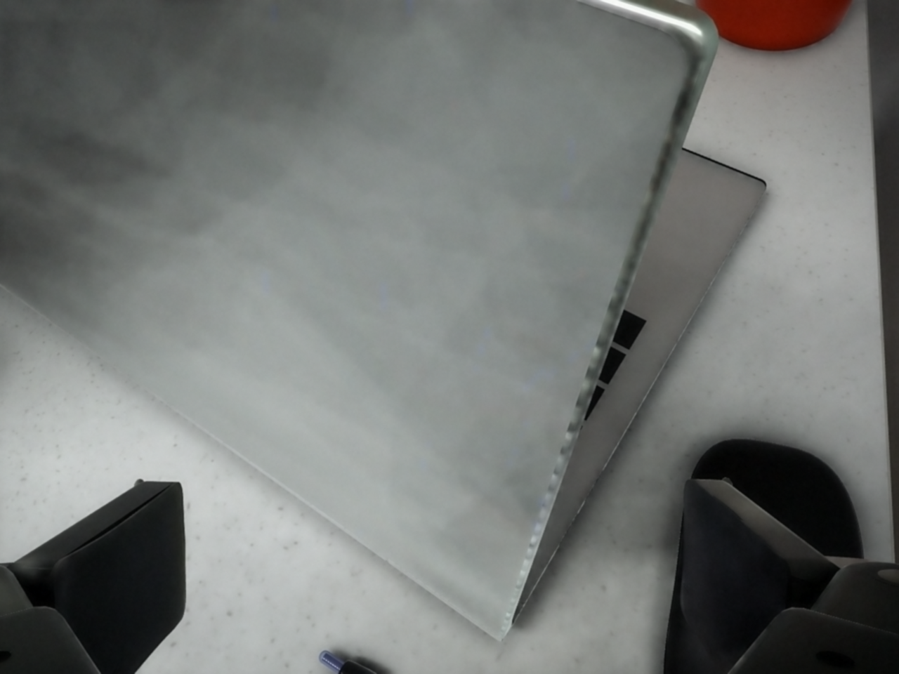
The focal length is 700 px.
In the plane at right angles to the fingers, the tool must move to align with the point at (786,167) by one hundred sixty-seven millimetres to the right and one hundred millimetres up.
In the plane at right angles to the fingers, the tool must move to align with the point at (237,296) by fifty-two millimetres to the left and forty-one millimetres up.
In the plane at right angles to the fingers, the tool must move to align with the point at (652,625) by seventy-nine millimetres to the right and eighty-three millimetres down.
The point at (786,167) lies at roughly three hundred thirty-nine millimetres from the camera.
